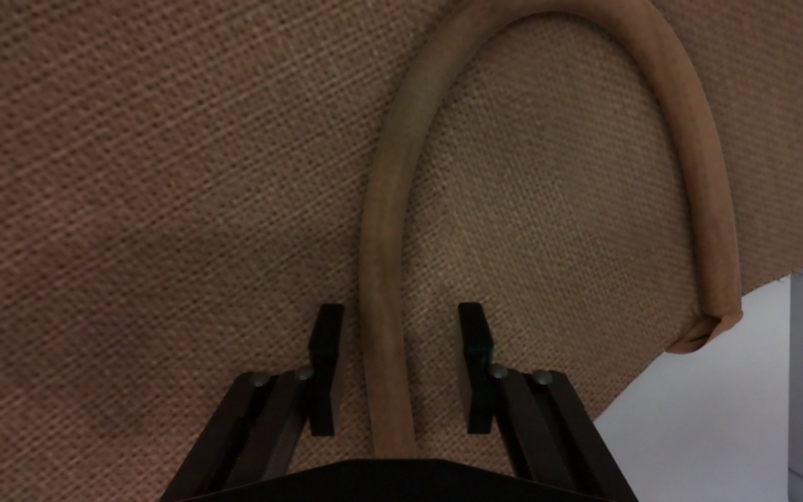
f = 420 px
1. You're looking through the wrist camera. How would you move to aim straight at point <235, 257> (metres)?
0.048 left; 0.019 up
2. Robot: what's my move to point <224, 120> in my own frame, on all axes (metres)?
0.047 left; 0.056 up; 0.020 forward
3. Determine the axial distance between the fingertips and point <737, 171>. Measure in metres.
0.063
4. How do I reposition the tool tip sideways and up or down so it's aimed at point <737, 171> (metres)?
0.133 right; 0.028 up
5. In gripper-forward terms, how far away is point <235, 257> from the tips (metres)?
0.010
